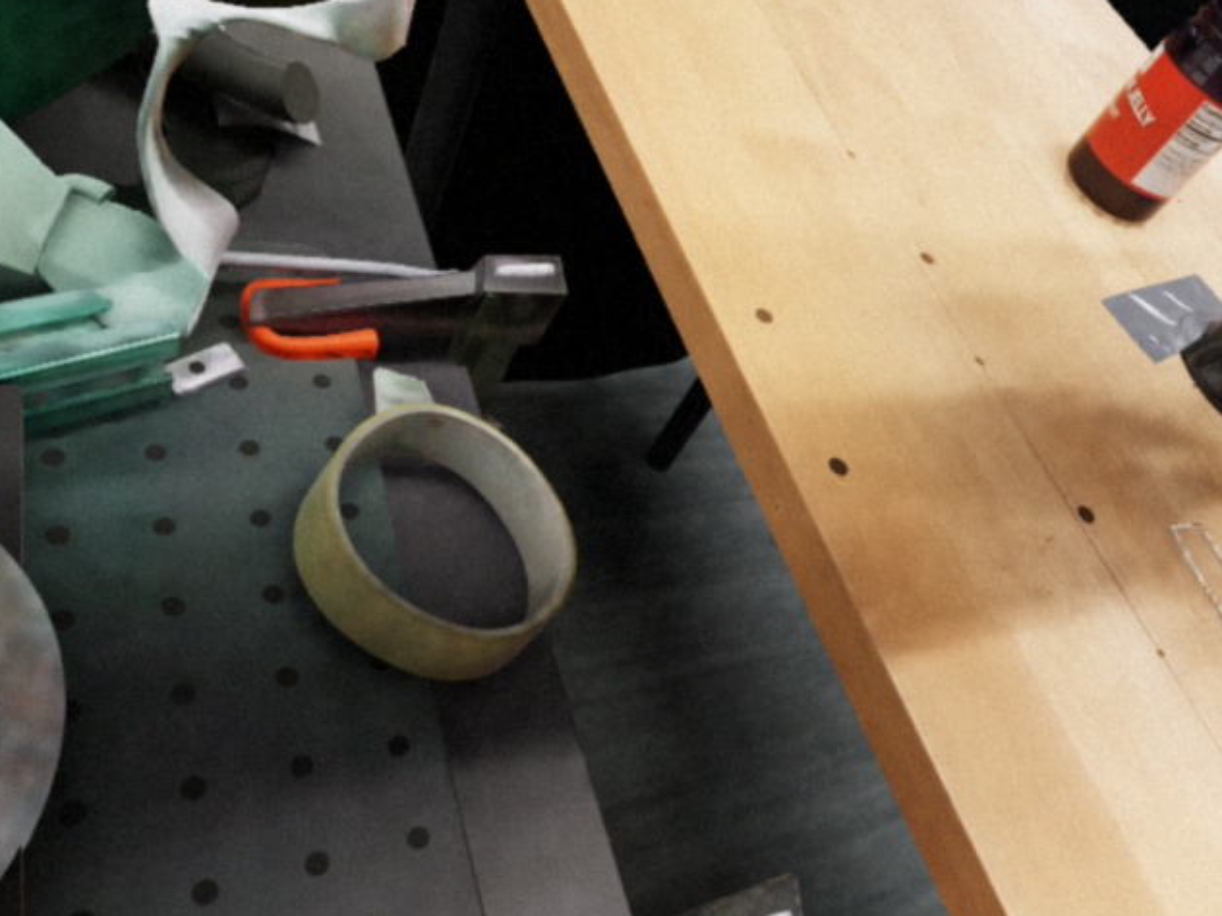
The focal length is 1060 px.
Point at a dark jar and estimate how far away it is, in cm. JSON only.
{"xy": [1134, 157], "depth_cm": 65.2}
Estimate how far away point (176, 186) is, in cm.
28.8
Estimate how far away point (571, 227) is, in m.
1.294
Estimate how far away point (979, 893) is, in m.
0.350
